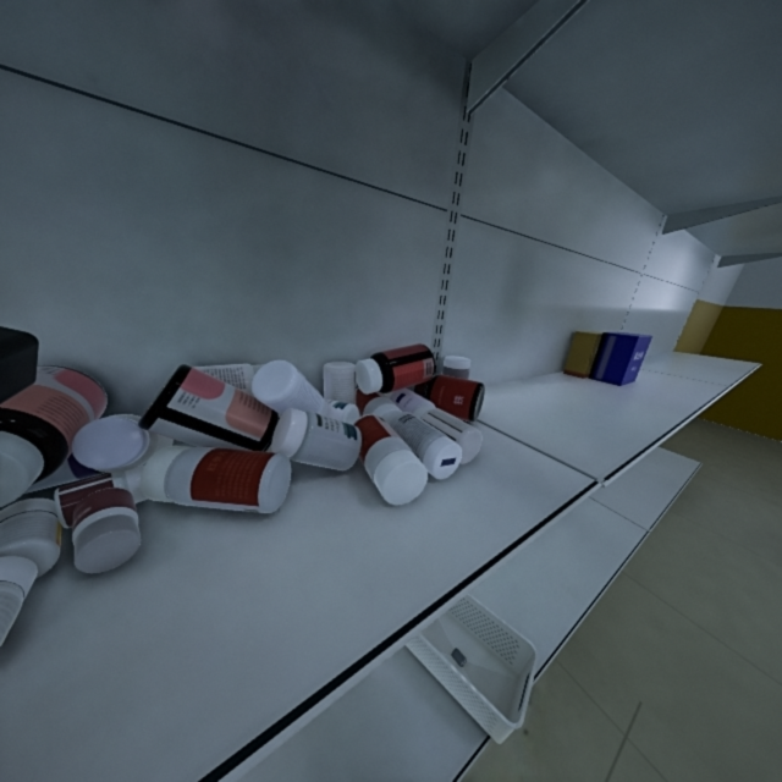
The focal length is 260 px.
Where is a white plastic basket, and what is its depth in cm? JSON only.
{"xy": [484, 672], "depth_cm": 56.4}
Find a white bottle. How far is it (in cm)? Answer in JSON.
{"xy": [339, 452], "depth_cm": 25.5}
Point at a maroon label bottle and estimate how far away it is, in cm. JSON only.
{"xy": [113, 545], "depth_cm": 16.8}
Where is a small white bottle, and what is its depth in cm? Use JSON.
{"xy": [36, 546], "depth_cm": 15.9}
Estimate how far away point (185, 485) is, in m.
0.203
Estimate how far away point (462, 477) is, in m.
0.286
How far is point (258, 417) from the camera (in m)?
0.250
